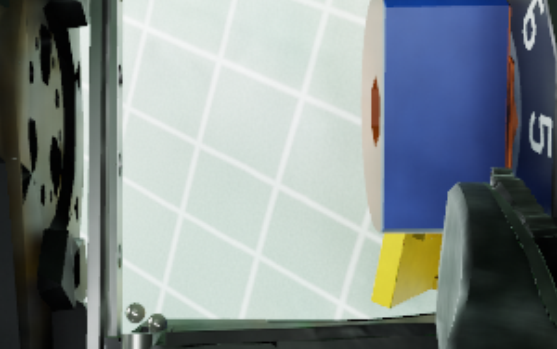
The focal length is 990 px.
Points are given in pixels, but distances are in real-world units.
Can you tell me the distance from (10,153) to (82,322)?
1.39 inches

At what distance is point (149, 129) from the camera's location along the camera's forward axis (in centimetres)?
48.0

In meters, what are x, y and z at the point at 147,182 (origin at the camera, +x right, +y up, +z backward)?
(-0.065, -0.004, -0.486)

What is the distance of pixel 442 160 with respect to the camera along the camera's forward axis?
15.6cm

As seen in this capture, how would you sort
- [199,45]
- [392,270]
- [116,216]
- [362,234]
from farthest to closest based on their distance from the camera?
1. [199,45]
2. [362,234]
3. [392,270]
4. [116,216]

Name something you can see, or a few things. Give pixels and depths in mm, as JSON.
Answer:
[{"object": "blue orange cylinder", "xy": [433, 77], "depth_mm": 154}]

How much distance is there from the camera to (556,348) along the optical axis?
0.267 feet

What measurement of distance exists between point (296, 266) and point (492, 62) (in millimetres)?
294

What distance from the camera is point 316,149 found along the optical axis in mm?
426

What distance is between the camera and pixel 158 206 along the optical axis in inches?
19.04

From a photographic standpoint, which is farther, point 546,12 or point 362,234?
point 362,234

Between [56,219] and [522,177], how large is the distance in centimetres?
8.0

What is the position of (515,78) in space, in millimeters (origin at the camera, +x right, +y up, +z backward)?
(35, 14, -151)

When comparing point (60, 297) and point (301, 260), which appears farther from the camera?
point (301, 260)

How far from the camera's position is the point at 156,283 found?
49.1 centimetres

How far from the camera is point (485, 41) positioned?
15.3cm

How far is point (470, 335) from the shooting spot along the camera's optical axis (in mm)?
84

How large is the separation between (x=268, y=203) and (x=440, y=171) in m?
0.29
